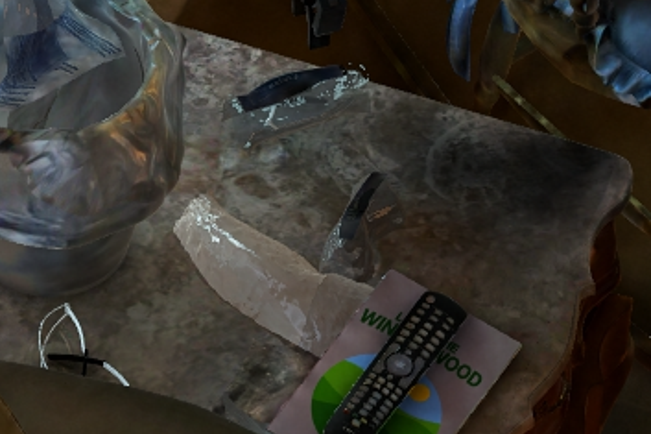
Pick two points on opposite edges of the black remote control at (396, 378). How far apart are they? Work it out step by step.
Physical span ≈ 4.8 cm
Edges: (373, 360), (411, 389)
Apparent span = √((411 - 373)² + (389 - 360)²) = 48 px
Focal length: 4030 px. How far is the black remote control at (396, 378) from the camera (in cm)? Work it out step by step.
Depth = focal length · physical span / apparent span = 4030 · 4.8 / 48 = 403.0 cm
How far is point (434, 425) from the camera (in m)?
3.928
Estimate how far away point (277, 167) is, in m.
4.171
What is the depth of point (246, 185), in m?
4.155
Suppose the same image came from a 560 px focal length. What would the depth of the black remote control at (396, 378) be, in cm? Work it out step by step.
Depth = focal length · physical span / apparent span = 560 · 4.8 / 48 = 56.0 cm
